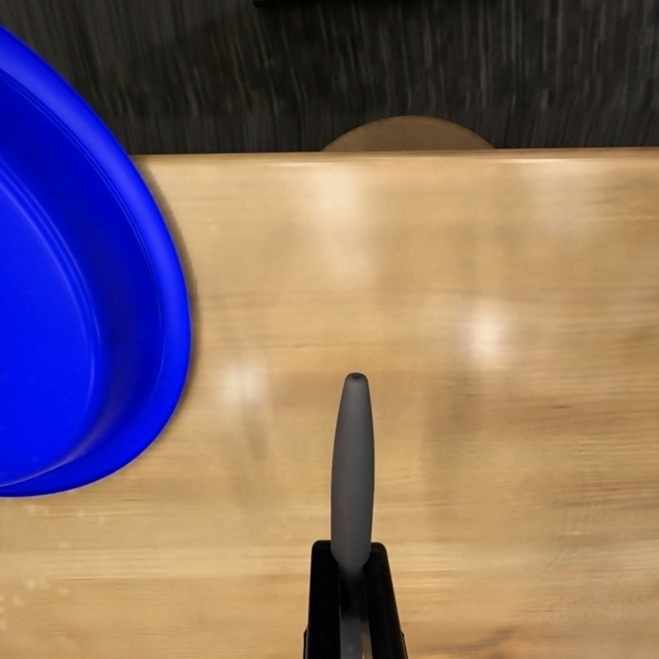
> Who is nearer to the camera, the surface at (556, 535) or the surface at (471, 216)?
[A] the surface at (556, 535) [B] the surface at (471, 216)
B
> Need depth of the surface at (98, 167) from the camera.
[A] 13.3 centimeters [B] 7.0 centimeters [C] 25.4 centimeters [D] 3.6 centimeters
A
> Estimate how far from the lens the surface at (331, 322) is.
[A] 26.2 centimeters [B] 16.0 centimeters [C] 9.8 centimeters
B
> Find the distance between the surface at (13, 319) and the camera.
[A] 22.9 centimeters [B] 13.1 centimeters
B
